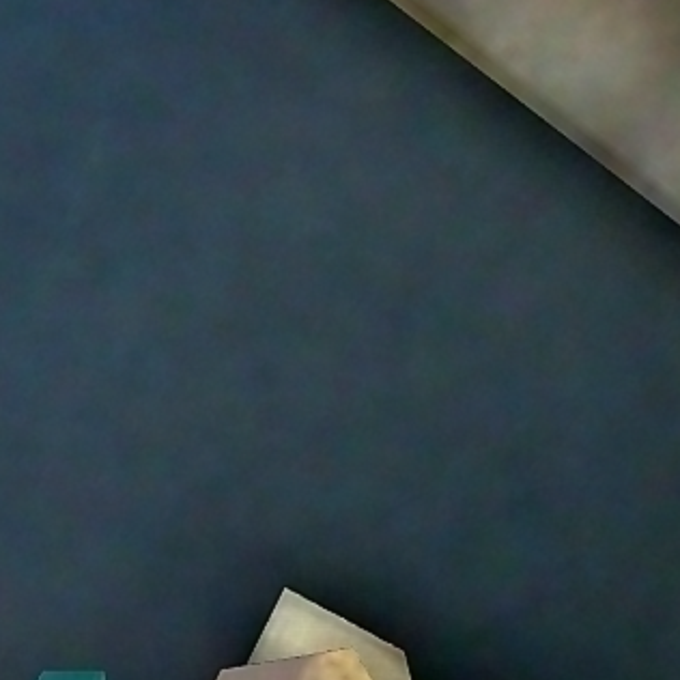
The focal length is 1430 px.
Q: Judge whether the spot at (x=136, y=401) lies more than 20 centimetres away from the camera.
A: No
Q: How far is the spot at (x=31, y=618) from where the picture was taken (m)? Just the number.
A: 0.14
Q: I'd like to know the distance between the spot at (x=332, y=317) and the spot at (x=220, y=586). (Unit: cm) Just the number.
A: 3
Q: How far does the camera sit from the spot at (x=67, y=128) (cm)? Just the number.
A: 13
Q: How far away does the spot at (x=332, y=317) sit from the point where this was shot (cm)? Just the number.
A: 13
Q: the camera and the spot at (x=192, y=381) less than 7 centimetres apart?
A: No
